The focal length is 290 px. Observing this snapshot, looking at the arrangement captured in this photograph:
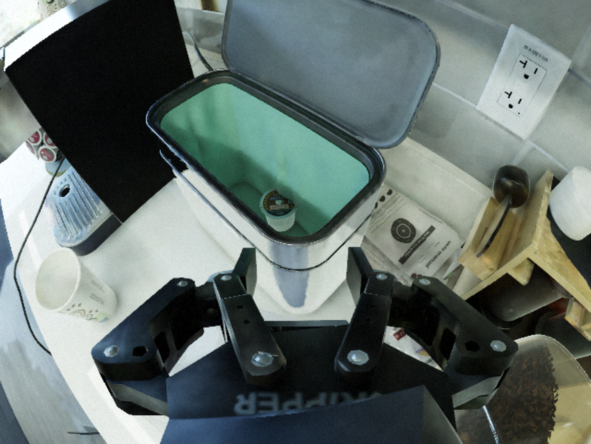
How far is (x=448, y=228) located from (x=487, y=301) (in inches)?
5.13

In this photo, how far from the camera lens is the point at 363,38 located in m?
0.19

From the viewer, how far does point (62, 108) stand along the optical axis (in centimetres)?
25.8

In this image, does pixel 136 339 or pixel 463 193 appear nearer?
pixel 136 339

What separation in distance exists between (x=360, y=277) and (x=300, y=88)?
0.631 feet

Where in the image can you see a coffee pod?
(278, 216)

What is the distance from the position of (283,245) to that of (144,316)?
0.11m

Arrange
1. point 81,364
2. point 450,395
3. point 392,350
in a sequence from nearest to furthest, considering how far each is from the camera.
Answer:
point 450,395, point 392,350, point 81,364

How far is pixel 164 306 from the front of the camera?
10.0 cm

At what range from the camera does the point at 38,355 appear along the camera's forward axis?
1.05 m

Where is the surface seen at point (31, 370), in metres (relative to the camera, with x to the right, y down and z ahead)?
(-1.452, 0.816, 0.999)

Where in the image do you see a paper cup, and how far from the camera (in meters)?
(54, 275), 0.309 meters

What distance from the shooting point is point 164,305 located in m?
0.10

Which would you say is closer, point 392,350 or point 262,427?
point 262,427

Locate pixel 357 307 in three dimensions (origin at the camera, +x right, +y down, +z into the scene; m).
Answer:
(0.021, 0.029, 0.095)

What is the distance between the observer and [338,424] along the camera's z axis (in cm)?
3.9

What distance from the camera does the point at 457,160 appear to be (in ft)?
1.17

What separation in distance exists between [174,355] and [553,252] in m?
0.31

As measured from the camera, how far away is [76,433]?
2.838 ft

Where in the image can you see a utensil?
[504, 209]
